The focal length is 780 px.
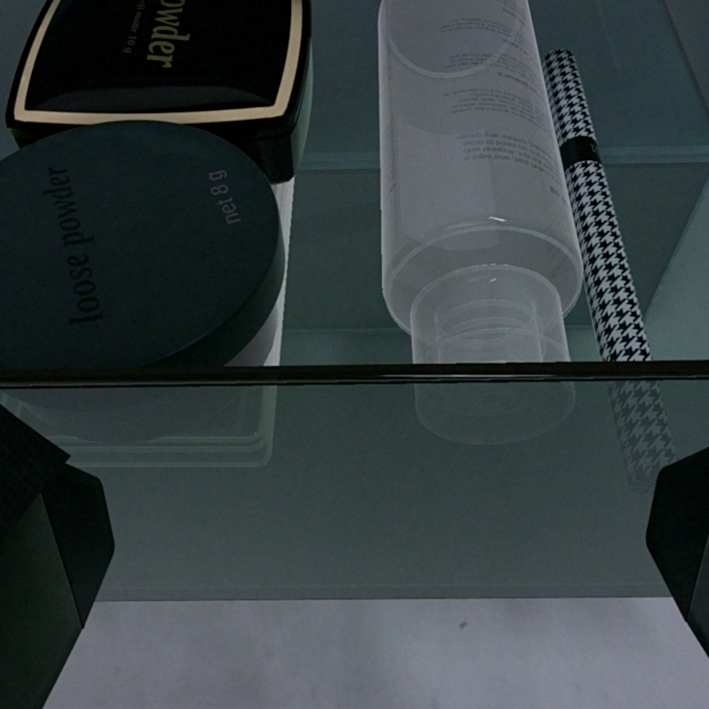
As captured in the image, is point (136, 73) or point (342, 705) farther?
point (342, 705)

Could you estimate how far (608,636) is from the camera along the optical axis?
22.0 centimetres

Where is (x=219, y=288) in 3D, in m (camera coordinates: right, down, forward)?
(-0.022, -0.011, 0.129)

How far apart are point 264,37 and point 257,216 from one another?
62 millimetres

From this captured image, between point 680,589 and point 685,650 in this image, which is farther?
point 685,650

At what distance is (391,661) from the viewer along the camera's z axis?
0.714ft

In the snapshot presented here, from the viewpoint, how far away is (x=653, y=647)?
218 mm

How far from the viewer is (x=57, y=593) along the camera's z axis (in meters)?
0.09

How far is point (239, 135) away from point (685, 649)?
0.18 metres

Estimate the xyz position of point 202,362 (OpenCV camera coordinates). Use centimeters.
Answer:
(-2.5, 0.1, 12.8)

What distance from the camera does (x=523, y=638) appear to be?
22.0 centimetres

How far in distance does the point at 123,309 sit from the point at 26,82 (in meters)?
0.08

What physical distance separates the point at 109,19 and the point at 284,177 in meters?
0.06

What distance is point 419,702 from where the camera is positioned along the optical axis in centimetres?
21.1

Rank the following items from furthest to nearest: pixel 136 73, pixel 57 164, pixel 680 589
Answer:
pixel 136 73 → pixel 57 164 → pixel 680 589

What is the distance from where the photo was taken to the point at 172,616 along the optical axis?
22.6cm

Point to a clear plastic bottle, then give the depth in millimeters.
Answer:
(485,118), 154 millimeters

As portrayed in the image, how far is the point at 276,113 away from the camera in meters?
0.17
